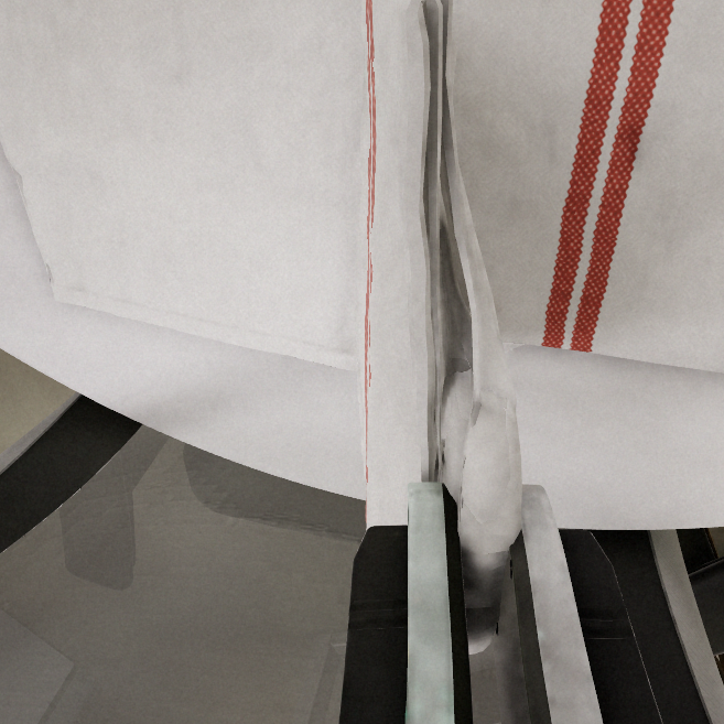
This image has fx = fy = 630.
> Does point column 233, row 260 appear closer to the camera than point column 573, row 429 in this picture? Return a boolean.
True
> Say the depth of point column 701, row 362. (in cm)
25.5 centimeters.
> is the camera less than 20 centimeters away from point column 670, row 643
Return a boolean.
False
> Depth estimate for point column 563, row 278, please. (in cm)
26.0 centimeters.
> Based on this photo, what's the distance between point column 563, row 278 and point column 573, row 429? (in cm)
8.9 centimeters.
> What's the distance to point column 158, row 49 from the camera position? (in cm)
23.7 centimeters.
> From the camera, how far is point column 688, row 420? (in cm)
29.4 centimeters.
